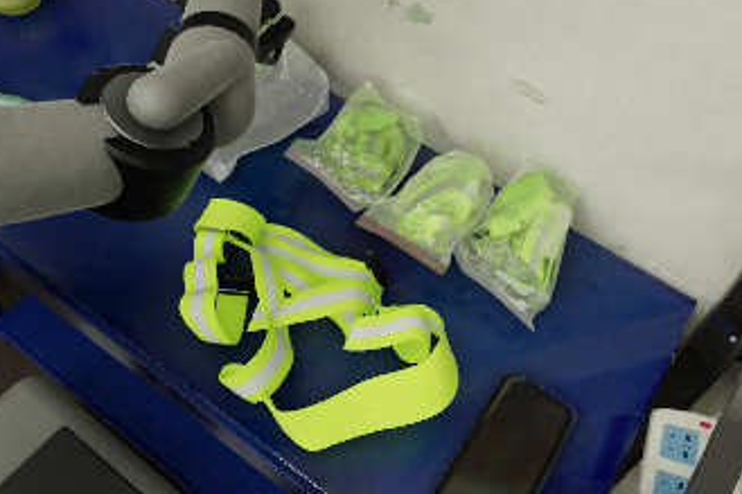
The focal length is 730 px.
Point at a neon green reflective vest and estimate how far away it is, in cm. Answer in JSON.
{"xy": [404, 328], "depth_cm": 68.2}
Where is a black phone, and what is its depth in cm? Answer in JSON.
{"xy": [513, 416], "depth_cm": 69.6}
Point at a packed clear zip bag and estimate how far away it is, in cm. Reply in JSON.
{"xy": [355, 140], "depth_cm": 83.0}
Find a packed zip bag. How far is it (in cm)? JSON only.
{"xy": [458, 201], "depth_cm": 78.4}
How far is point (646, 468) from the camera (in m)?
0.674
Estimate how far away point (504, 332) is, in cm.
76.3
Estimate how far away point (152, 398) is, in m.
1.344
